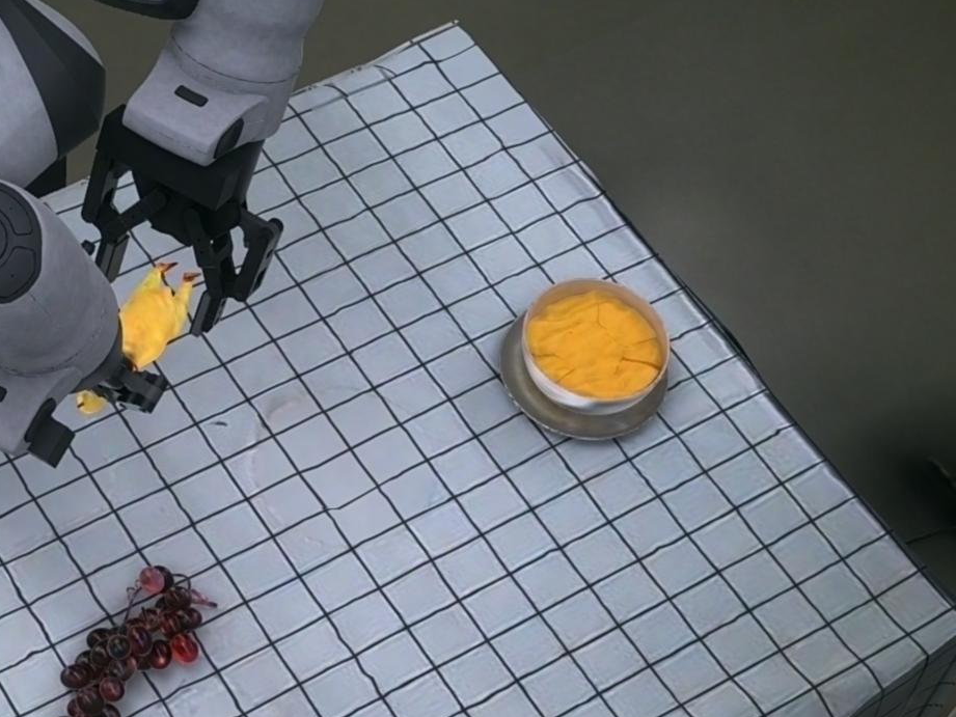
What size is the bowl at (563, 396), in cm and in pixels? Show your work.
Actual span ≈ 11.9 cm
Opposite edges: (522, 346), (670, 346)
Span in the image = 670 - 522 = 148 px
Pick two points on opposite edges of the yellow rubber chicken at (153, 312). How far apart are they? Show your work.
Actual span ≈ 4.3 cm
Opposite edges: (129, 297), (180, 330)
Span in the image = sqrt((180 - 129)^2 + (330 - 297)^2) = 61 px
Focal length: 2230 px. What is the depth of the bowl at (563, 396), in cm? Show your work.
Depth = focal length * actual span / span in the image = 2230 * 11.9 / 148 = 179.3 cm
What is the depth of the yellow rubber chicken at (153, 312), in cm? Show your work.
Depth = focal length * actual span / span in the image = 2230 * 4.3 / 61 = 157.2 cm
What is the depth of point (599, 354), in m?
1.740
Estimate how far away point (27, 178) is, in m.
1.316
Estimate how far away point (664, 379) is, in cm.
176.7
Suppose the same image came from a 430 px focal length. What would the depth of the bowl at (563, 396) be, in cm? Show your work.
Depth = focal length * actual span / span in the image = 430 * 11.9 / 148 = 34.6 cm
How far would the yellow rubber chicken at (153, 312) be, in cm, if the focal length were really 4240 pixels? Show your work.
Depth = focal length * actual span / span in the image = 4240 * 4.3 / 61 = 298.9 cm
